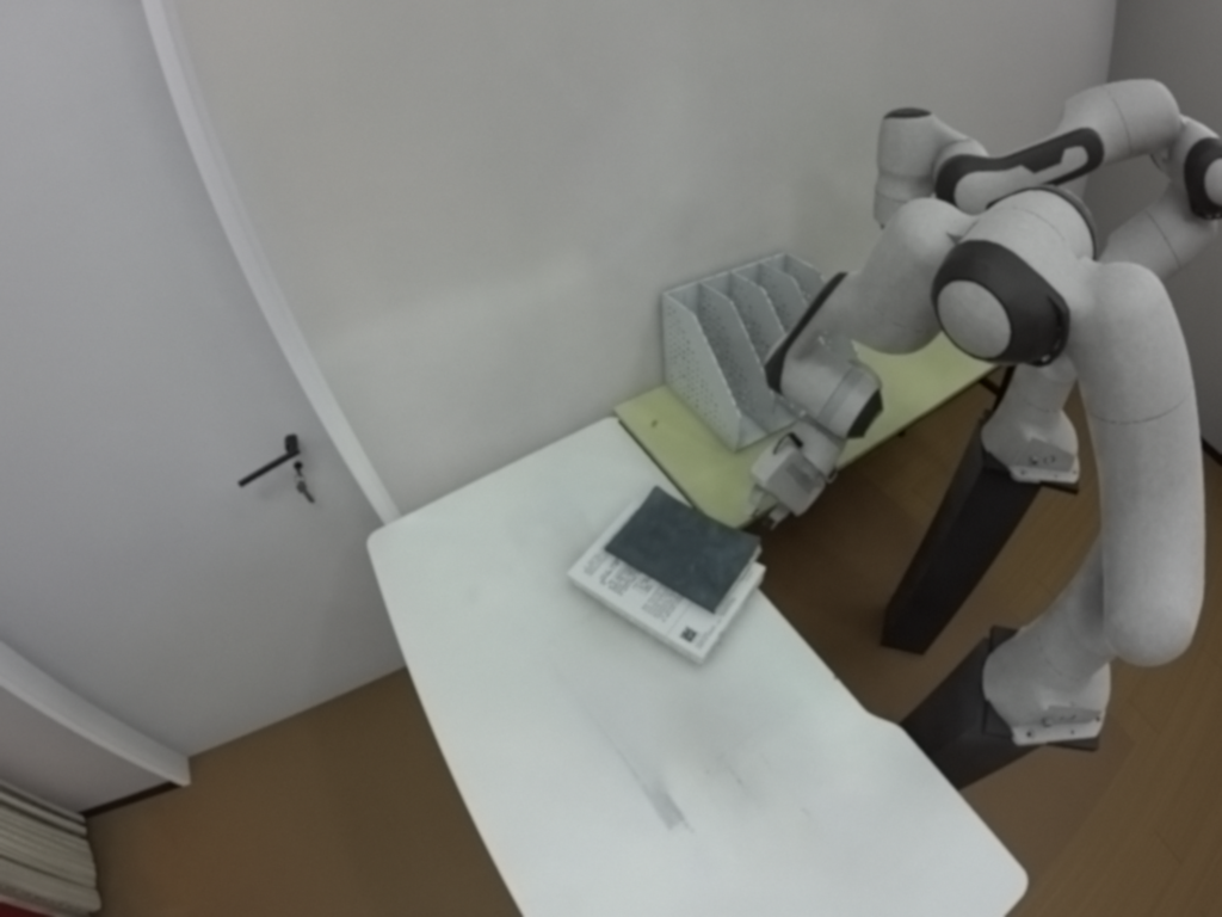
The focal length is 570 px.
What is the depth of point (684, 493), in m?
1.045
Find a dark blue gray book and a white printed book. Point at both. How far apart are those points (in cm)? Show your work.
Dark blue gray book: pixel (677, 542), depth ≈ 89.8 cm
White printed book: pixel (643, 608), depth ≈ 83.7 cm
Offset in the image plane ≈ 10.7 cm
Depth offset = 89.8 − 83.7 = 6.1 cm
Straight-line distance = √(offset in the image plane² + depth offset²) = √(10.7² + 6.1²) = 12.3 cm
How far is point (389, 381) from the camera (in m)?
0.921
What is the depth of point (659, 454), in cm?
110.4
